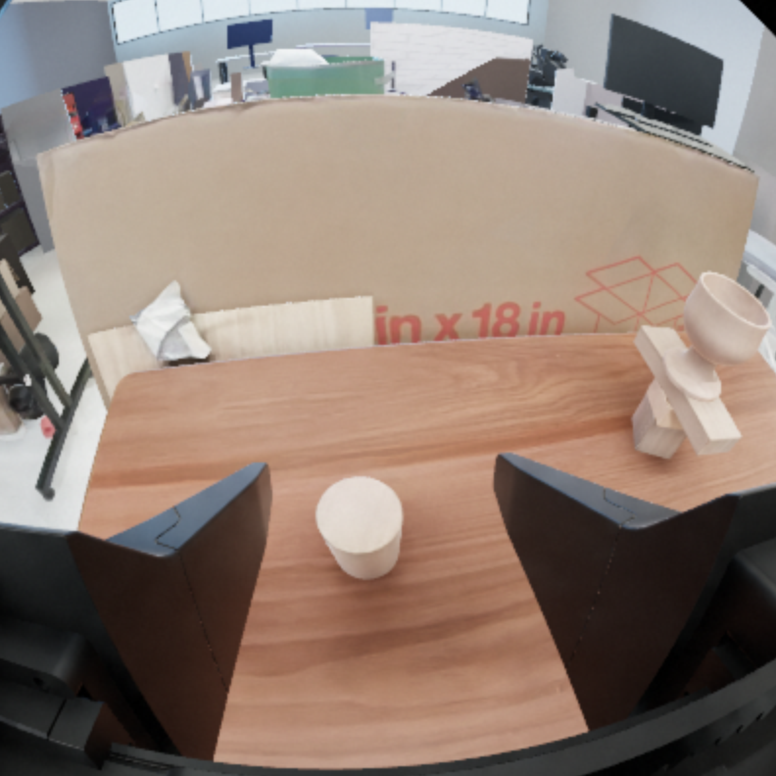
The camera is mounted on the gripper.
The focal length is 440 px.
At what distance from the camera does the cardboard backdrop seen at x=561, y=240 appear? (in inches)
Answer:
11.2
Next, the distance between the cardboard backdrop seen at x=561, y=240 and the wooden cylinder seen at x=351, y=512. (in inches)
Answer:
10.3
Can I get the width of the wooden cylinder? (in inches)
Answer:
1.2
